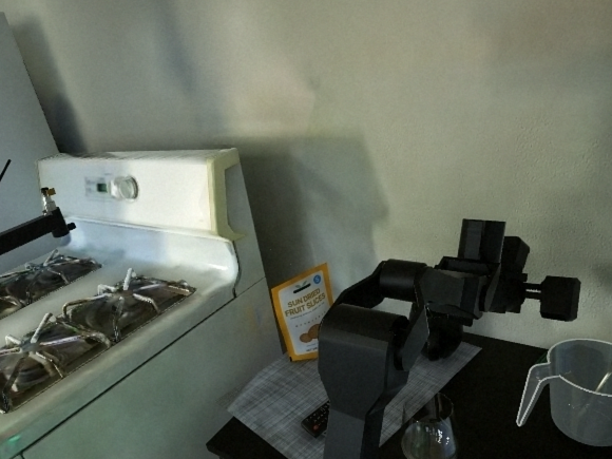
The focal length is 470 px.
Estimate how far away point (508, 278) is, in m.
0.676
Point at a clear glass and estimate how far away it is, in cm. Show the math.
Position in the image: (428, 451)
Edges: (401, 430), (458, 430)
Size in pixels = 458 − 401 = 57 px
Real size ≈ 8.2 cm
Distance from the camera = focal length × real size / size in pixels = 470 × 8.2 / 57 = 67.6 cm
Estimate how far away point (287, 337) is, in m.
0.987
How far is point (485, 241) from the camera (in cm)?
63.5
